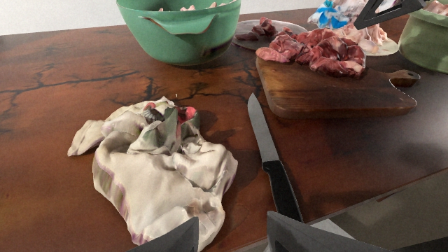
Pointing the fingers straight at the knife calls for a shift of 6.0 centimetres to the right and 0.5 centimetres up.
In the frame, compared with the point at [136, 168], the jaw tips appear lower.
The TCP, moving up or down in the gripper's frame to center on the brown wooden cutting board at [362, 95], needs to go 9.4 centimetres up.
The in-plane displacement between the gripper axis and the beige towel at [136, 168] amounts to 9.6 centimetres to the left and 0.4 centimetres up.
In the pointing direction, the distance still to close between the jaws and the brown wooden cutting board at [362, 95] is 23.6 centimetres.
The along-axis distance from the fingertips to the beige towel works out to 8.7 centimetres.
